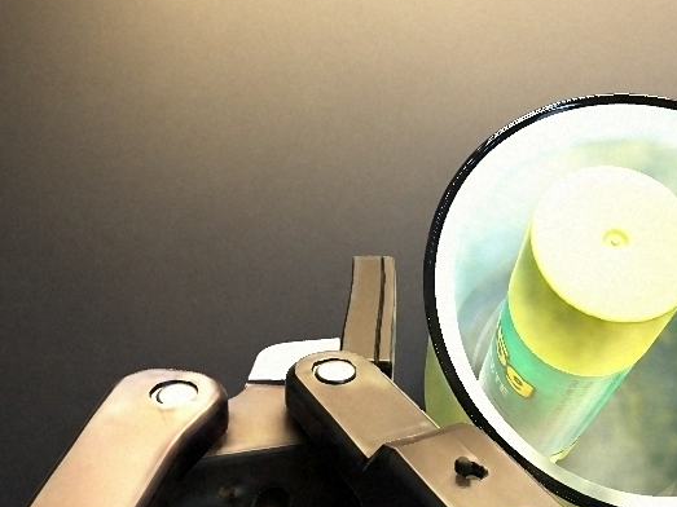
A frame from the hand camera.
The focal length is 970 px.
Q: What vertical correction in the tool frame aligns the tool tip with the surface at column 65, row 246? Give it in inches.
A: It's 1.4 inches down.
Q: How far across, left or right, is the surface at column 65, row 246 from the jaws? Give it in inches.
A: Something like 5.3 inches to the left.
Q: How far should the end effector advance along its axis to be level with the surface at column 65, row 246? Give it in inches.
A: 4.6 inches forward.
